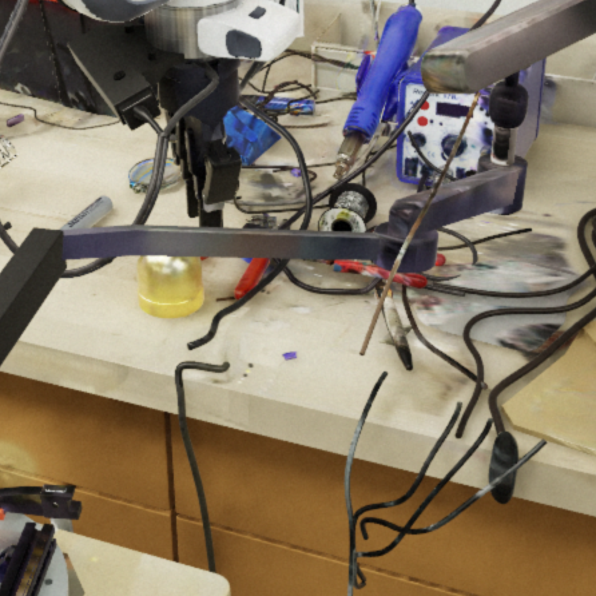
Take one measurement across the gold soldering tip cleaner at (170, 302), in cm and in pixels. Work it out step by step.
Actual span ≈ 6.4 cm
Endpoints: (139, 305), (202, 301)
Span in the image = √((202 − 139)² + (305 − 301)²) = 63 px
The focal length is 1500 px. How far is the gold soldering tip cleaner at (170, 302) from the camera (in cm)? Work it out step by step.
Distance from the camera = focal length × actual span ÷ span in the image = 1500 × 6.4 ÷ 63 = 152.4 cm
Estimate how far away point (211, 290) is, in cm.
154.1
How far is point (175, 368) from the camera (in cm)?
143.2
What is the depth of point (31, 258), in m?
0.981
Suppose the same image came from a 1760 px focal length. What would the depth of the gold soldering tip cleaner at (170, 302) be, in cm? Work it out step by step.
Distance from the camera = focal length × actual span ÷ span in the image = 1760 × 6.4 ÷ 63 = 178.8 cm
